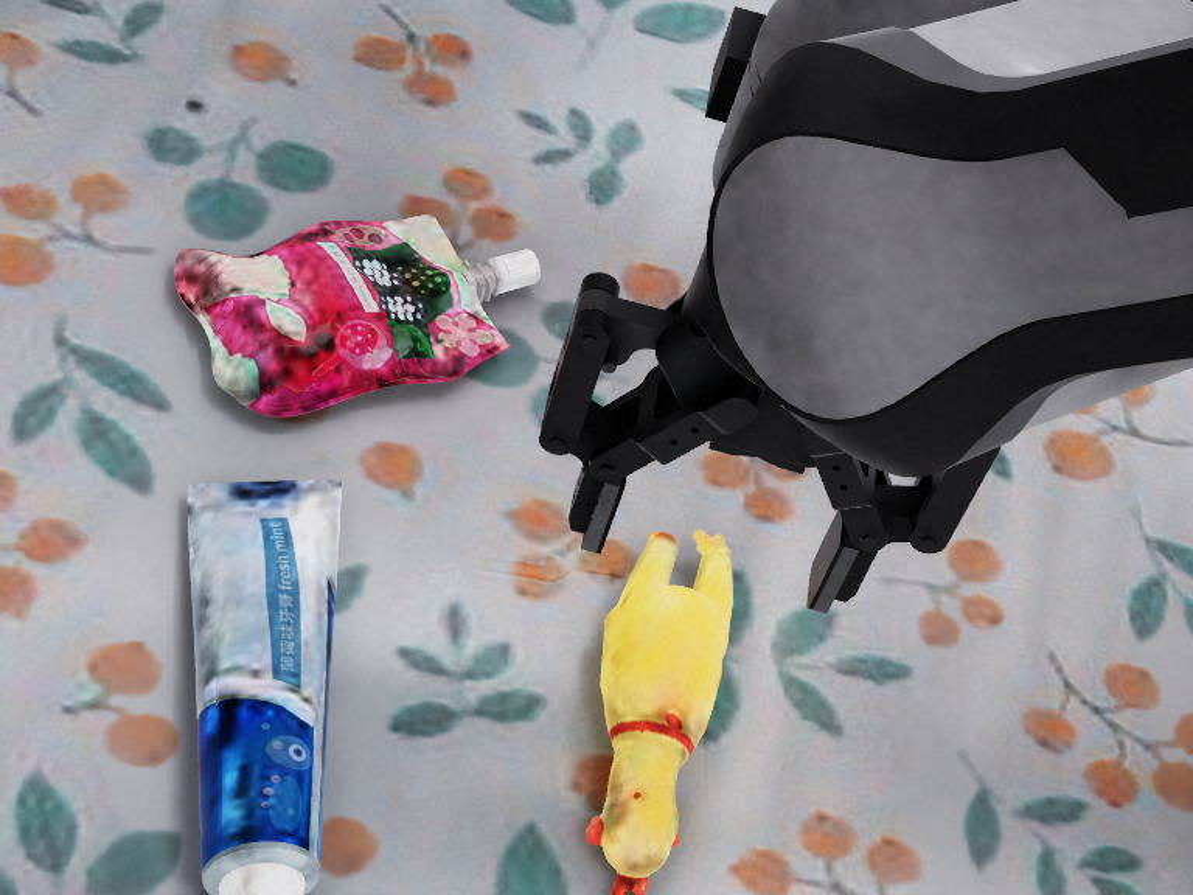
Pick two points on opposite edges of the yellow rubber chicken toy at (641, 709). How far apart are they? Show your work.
True size ≈ 3.8 cm
Opposite edges: (604, 705), (709, 719)
Size in the image = √((709 - 604)² + (719 - 705)²) = 106 px
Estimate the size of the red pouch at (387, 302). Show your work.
True size ≈ 12.2 cm
Opposite edges: (208, 338), (500, 281)
Size in the image = √((500 - 208)² + (338 - 281)²) = 298 px
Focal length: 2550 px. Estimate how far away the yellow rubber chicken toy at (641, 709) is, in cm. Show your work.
Distance from the camera = focal length · true size / size in the image = 2550 · 3.8 / 106 = 91.4 cm
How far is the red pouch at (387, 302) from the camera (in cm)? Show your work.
Distance from the camera = focal length · true size / size in the image = 2550 · 12.2 / 298 = 104.4 cm
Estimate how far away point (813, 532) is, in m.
1.002
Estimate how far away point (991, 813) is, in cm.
93.5
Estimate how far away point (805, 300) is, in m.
0.553
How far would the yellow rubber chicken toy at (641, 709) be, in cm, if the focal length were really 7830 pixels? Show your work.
Distance from the camera = focal length · true size / size in the image = 7830 · 3.8 / 106 = 280.7 cm
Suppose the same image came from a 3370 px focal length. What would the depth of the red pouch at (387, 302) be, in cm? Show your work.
Distance from the camera = focal length · true size / size in the image = 3370 · 12.2 / 298 = 138.0 cm
